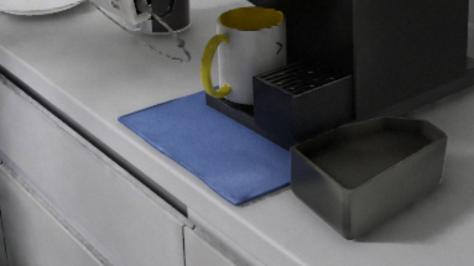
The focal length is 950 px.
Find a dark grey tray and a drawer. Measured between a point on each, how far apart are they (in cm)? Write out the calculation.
Dark grey tray: pixel (336, 172), depth ≈ 95.2 cm
Drawer: pixel (154, 251), depth ≈ 116.9 cm
Gap across the image ≈ 21.3 cm
Depth gap = 116.9 - 95.2 = 21.7 cm
Total distance = √(gap across the image² + depth gap²) = √(21.3² + 21.7²) = 30.4 cm
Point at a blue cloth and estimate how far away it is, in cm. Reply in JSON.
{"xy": [167, 129], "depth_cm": 114.6}
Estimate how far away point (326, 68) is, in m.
1.114
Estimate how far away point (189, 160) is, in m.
1.072
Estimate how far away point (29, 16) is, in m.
1.568
